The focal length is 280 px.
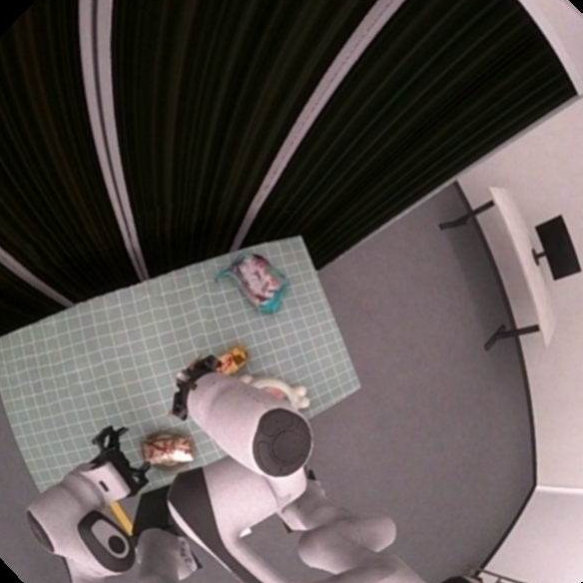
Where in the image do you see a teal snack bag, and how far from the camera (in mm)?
(266,298), 874 mm

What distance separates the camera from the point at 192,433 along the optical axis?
701 mm

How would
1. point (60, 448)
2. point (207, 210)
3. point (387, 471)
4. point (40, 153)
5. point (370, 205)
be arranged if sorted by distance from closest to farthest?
1. point (40, 153)
2. point (60, 448)
3. point (207, 210)
4. point (370, 205)
5. point (387, 471)

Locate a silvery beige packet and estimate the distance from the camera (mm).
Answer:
(159,448), 615 mm

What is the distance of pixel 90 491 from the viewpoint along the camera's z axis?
27.4 centimetres

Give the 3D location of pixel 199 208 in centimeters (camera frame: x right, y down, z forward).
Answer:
(-31.2, -28.1, 87.2)

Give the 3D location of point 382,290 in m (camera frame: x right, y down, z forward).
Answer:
(0.685, -0.005, 2.001)

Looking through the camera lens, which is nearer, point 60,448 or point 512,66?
point 512,66

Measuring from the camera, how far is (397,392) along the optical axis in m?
1.819

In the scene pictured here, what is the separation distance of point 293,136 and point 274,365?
0.690 metres

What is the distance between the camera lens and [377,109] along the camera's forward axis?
1.895 feet

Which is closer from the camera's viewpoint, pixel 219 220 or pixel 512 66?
pixel 512 66

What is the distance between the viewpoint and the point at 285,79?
471 mm

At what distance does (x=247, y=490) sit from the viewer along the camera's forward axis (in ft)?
0.794

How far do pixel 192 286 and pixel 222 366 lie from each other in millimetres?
262

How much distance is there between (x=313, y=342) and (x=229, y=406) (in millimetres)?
680

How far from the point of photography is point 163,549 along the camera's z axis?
469mm

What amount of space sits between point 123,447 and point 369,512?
1.768 meters

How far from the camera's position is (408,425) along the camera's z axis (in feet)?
5.848
